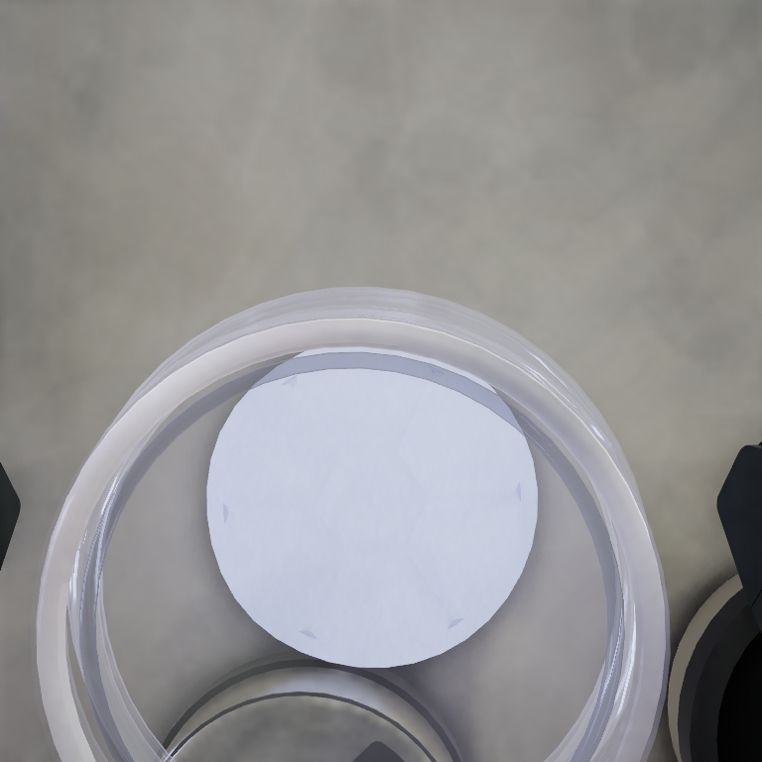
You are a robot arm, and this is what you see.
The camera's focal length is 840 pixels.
How far forward of the tool tip is pixel (x=525, y=129), along the tool axis? (Unit: millimeters) -> That'd be 72 mm.
I need the approach-axis distance from the fingertips to pixel (x=561, y=25). (Unit: millimeters) -> Approximately 85 mm.
For the next grasp on pixel (x=525, y=129), shift left or shift right? -> Right!
What forward distance along the gripper's axis separates the fingertips from pixel (x=520, y=275)? (Unit: millimeters) -> About 54 mm.
Left or right of the gripper: pixel (x=561, y=25)? -> From what I can see, right.
Looking at the image, is pixel (x=520, y=275) situated on the gripper's left or right? -> The answer is right.
